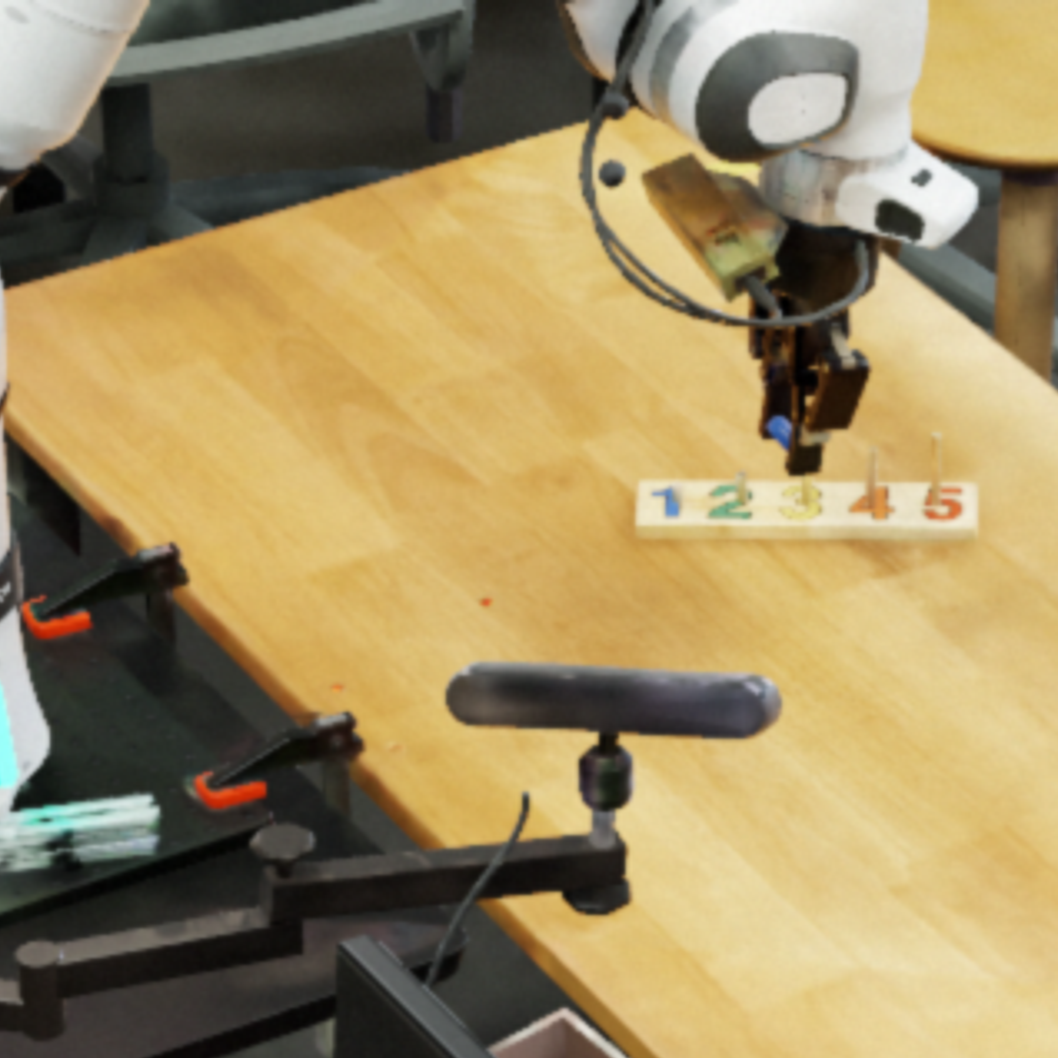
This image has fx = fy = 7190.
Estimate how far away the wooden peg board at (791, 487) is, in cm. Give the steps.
Physical size ≈ 21.5 cm
Edge pixels: (638, 487), (977, 487)
Apparent size = 977 − 638 = 339 px
Depth = focal length × physical size / apparent size = 7190 × 21.5 / 339 = 456.0 cm
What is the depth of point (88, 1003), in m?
4.146
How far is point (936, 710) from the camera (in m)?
4.382
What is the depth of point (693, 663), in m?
4.434
